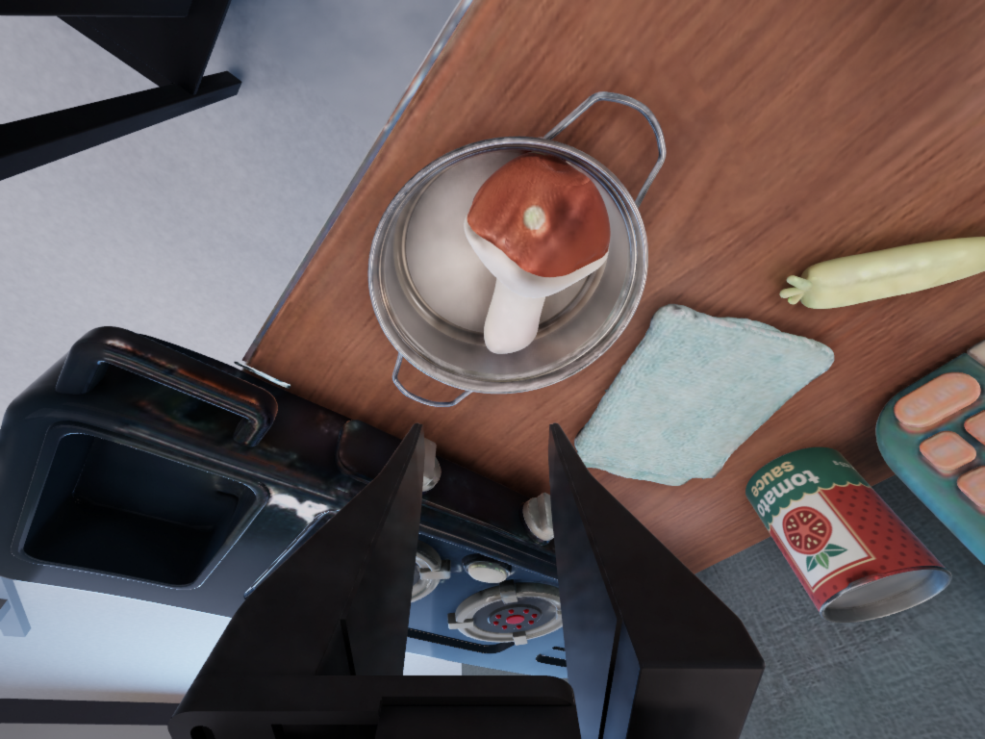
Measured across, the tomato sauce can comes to 6.6 cm.
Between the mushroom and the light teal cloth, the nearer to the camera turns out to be the mushroom.
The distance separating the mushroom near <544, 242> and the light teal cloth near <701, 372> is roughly 13.3 cm.
